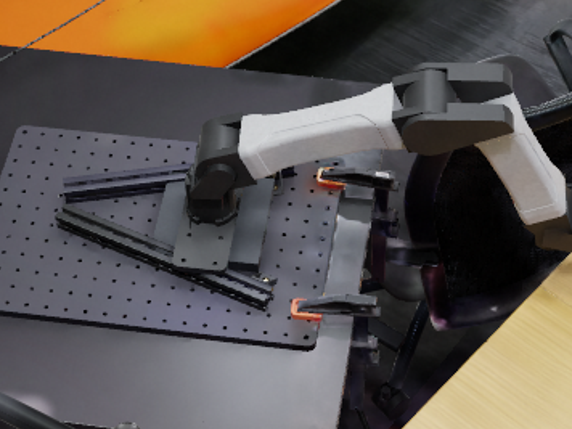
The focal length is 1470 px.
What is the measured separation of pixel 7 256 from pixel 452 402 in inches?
23.53

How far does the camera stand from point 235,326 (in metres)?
1.811

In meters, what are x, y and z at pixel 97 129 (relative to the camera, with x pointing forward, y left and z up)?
(2.032, 0.262, 0.118)

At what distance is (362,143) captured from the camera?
5.663 feet

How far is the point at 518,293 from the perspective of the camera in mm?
2263

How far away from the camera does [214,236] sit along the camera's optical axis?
1848mm

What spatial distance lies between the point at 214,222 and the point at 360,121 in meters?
0.264

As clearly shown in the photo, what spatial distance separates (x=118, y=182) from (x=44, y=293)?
0.182 metres

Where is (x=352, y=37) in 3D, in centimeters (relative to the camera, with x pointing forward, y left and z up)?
(323.4, -14.6, 38.8)

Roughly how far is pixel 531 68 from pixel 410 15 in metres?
0.796

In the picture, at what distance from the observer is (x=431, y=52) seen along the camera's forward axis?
320.1cm

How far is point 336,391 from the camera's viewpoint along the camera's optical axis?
176.6 centimetres

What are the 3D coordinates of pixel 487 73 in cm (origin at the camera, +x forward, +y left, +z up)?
(169.4, -23.2, 16.3)

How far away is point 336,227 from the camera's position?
1918 millimetres

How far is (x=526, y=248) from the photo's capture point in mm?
2236

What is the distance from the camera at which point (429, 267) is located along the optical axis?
7.086 ft

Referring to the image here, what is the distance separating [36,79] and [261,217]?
0.432 meters
